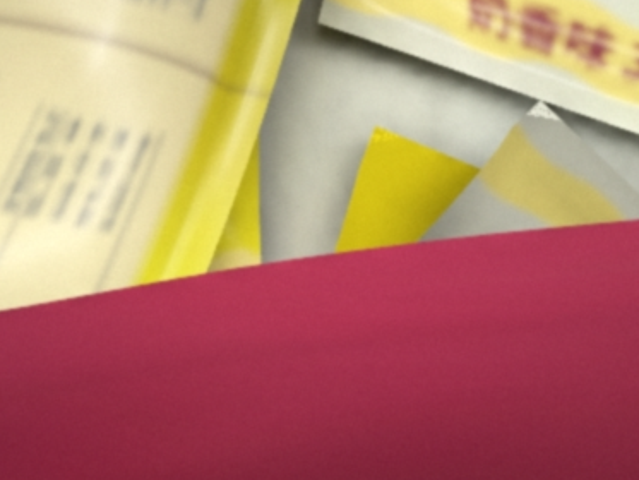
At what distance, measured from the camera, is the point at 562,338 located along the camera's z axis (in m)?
0.085

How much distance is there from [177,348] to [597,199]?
0.096 m

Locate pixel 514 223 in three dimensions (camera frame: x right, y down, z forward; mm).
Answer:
(31, -3, 158)

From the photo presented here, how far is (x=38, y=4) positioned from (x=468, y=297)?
4.08 inches

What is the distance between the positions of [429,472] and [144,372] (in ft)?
0.088

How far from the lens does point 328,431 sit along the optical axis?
8.3 cm

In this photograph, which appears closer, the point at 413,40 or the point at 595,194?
the point at 595,194

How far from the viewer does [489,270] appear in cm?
8.8

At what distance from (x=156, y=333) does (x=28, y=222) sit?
0.244ft

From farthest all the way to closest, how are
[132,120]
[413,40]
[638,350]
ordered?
[413,40] → [132,120] → [638,350]

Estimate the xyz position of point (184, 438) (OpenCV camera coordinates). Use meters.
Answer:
(-0.012, 0.017, 0.084)

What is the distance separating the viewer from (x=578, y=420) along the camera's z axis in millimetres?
82

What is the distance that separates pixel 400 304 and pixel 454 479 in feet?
0.053

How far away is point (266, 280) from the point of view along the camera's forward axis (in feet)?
0.294

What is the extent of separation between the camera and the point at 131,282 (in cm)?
16.0

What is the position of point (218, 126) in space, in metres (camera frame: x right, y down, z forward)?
(-0.017, -0.019, 0.166)

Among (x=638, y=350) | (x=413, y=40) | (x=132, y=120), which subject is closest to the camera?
(x=638, y=350)

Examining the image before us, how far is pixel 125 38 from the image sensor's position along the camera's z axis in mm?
160

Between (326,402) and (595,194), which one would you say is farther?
(595,194)

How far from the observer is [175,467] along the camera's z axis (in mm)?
83

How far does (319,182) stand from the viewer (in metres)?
0.189
